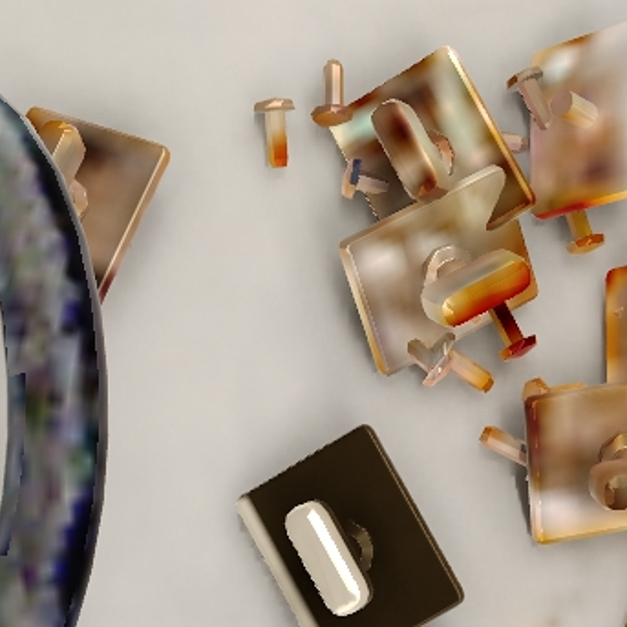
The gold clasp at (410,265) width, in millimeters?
25
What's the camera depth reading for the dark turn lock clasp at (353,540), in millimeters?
249
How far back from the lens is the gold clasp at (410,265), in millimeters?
264
